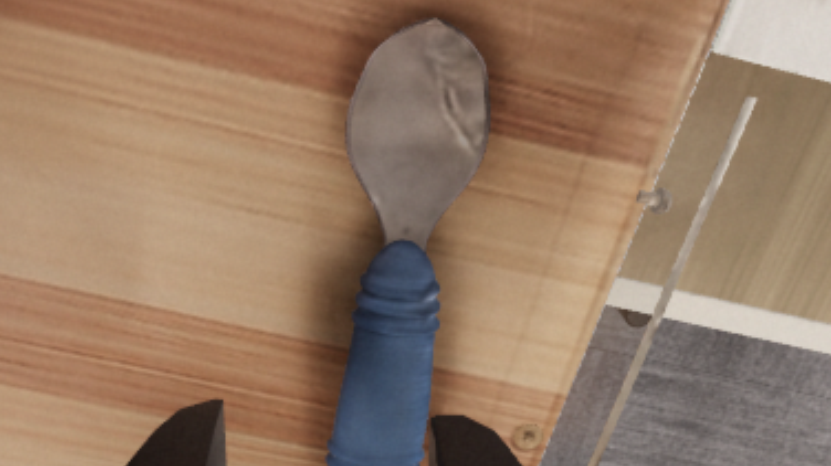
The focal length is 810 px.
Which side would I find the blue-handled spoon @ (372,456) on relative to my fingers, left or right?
right

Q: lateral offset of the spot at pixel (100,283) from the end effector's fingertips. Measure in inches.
2.1 left

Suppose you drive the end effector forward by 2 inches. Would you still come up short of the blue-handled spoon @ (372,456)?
No.

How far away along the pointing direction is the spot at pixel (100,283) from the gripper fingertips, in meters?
0.037

